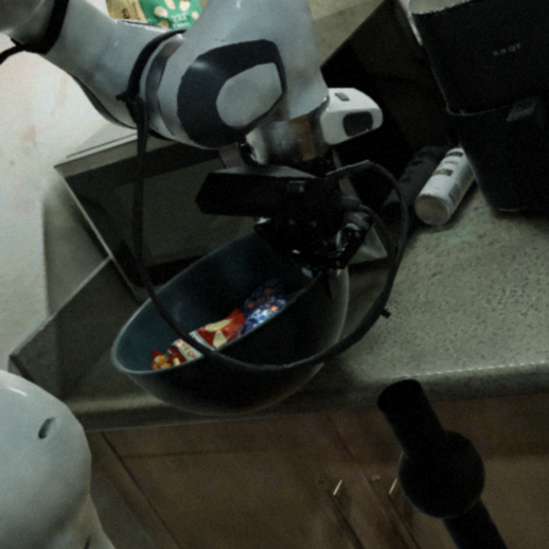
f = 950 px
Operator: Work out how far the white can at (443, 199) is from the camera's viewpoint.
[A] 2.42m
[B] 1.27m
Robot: B
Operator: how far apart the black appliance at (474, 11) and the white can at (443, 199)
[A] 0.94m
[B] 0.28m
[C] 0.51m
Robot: B
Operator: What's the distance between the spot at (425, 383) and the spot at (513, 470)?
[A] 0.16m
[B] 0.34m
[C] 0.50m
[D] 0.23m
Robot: A
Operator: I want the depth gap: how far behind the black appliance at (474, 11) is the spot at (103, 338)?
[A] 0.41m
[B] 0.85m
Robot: A
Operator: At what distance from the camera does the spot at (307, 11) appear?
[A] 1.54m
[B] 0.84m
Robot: B
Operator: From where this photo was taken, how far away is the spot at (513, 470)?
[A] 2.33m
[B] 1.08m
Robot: B
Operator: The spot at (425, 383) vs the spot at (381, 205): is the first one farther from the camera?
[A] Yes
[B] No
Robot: B
